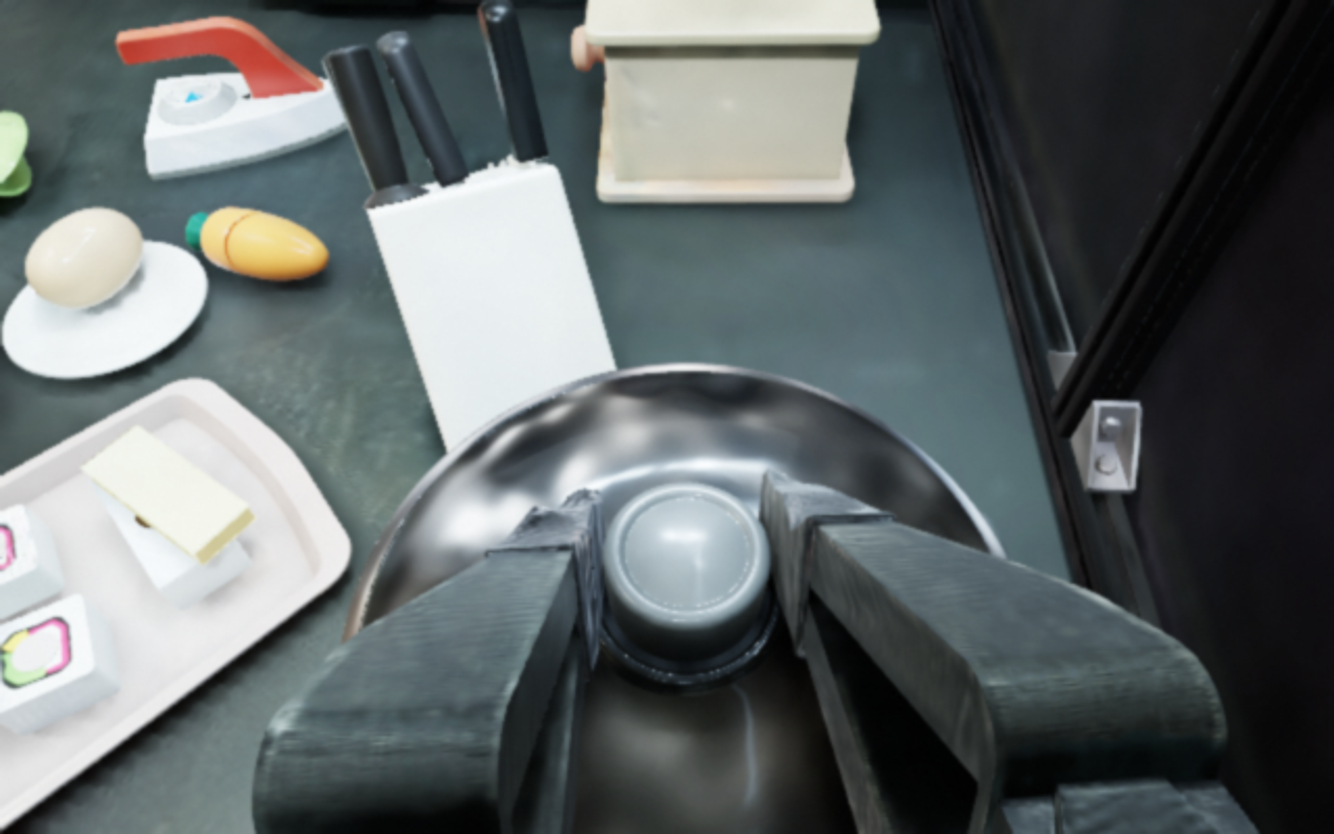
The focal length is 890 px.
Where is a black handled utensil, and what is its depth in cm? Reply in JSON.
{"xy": [372, 124], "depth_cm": 31.2}
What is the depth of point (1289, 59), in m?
0.252
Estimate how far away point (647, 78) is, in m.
0.472
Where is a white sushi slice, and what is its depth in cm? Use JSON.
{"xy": [67, 651], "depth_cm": 33.4}
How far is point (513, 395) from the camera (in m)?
0.348
